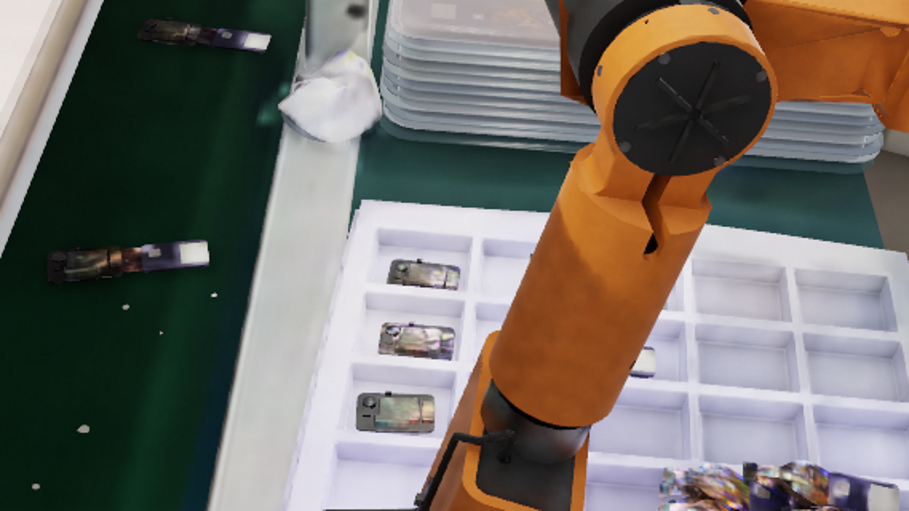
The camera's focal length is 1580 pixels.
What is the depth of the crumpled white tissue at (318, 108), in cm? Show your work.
True span ≈ 6.2 cm
Edge pixels: (289, 126), (373, 78)
Apparent span = √((373 - 289)² + (126 - 78)²) = 97 px
Depth = focal length · true span / apparent span = 1580 · 6.2 / 97 = 101.0 cm
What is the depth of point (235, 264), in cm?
89.2
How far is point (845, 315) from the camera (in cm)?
90.2
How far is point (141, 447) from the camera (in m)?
0.779
